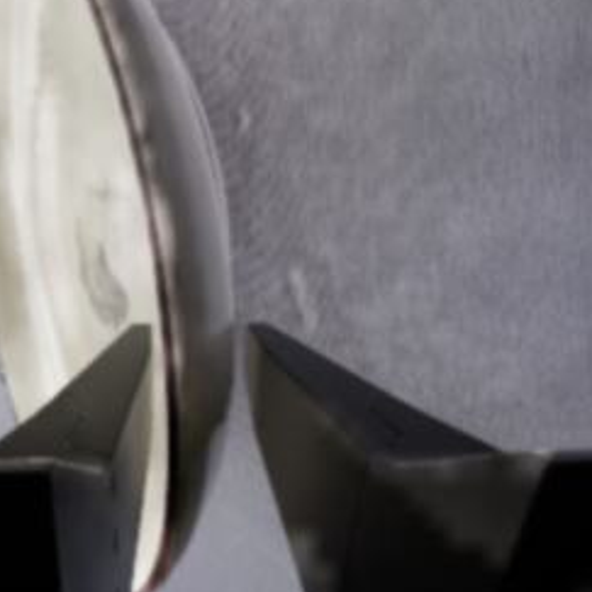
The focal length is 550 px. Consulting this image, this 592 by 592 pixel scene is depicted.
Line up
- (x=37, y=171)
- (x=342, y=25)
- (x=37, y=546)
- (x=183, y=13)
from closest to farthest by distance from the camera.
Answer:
(x=37, y=546) → (x=342, y=25) → (x=183, y=13) → (x=37, y=171)

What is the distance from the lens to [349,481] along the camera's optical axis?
0.07 meters

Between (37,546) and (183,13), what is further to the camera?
(183,13)

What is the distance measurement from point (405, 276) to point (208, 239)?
2.59 inches

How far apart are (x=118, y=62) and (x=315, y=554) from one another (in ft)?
0.24

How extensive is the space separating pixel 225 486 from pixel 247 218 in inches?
3.95

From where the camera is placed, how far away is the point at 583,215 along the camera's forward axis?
11.5 centimetres

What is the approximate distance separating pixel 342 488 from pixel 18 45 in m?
0.17

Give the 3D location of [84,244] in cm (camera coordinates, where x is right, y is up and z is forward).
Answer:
(-6.8, 1.6, 16.7)

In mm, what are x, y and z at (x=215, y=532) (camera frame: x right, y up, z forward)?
(-33, -91, 211)

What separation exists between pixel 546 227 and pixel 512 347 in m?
0.03

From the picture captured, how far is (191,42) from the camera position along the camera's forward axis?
0.497ft

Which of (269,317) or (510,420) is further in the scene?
(269,317)

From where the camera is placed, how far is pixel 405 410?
77 millimetres

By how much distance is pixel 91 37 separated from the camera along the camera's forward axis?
12.5cm

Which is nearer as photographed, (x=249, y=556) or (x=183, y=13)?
(x=183, y=13)

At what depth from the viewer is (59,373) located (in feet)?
0.66

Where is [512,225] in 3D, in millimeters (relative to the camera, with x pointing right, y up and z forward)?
(40, 14, 121)

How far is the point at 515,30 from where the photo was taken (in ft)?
0.36

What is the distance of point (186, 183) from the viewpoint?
7.9 centimetres

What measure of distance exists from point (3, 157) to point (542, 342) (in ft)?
0.61

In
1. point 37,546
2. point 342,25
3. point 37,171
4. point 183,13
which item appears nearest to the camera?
point 37,546

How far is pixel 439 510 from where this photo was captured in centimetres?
5.4
